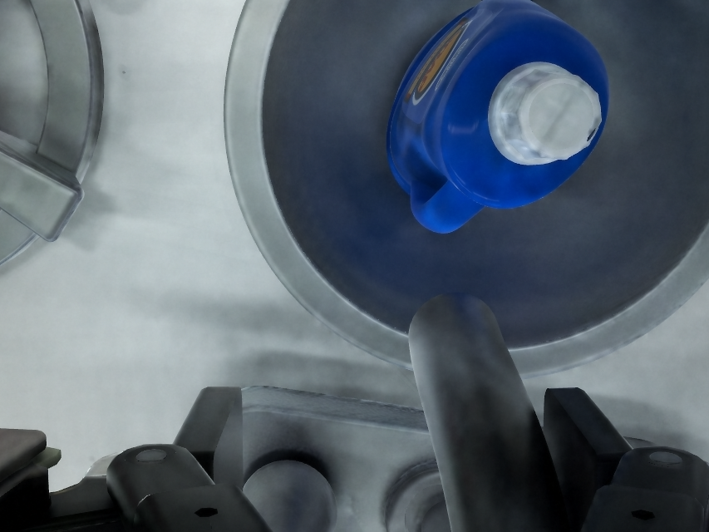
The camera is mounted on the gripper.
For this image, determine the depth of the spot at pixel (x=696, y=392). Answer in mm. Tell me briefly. Its depth is about 310 mm.
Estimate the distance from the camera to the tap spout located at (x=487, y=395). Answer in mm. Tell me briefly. Close to 165 mm.
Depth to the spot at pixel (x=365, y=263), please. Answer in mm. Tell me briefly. Depth: 328 mm.
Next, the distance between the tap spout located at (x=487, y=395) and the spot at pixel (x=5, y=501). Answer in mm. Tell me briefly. The distance is about 82 mm.
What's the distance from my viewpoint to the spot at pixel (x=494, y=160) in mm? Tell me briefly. 251 mm from the camera.
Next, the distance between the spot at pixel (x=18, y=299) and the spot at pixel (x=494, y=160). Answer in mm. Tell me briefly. ~151 mm
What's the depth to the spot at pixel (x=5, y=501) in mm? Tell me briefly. About 115 mm from the camera.
